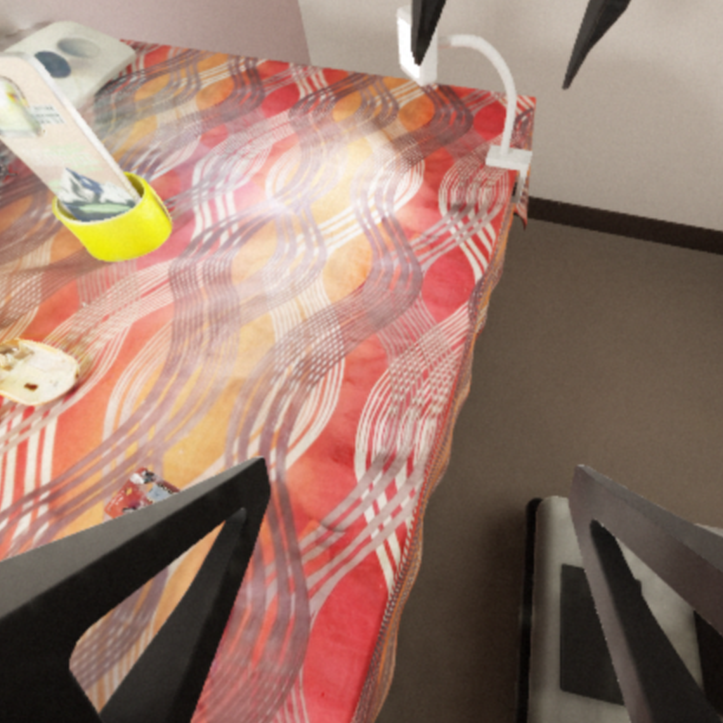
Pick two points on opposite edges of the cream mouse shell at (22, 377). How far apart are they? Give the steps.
True size ≈ 5.7 cm
Edge pixels: (15, 402), (35, 341)
Size in the image = √((35 - 15)² + (402 - 341)²) = 64 px
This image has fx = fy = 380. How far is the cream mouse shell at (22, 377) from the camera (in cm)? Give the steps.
Distance from the camera = focal length × true size / size in the image = 380 × 5.7 / 64 = 33.8 cm
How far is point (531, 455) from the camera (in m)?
1.062
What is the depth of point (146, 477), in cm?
29.8
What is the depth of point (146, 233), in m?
0.418
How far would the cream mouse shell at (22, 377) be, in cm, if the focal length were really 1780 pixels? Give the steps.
Distance from the camera = focal length × true size / size in the image = 1780 × 5.7 / 64 = 158.5 cm
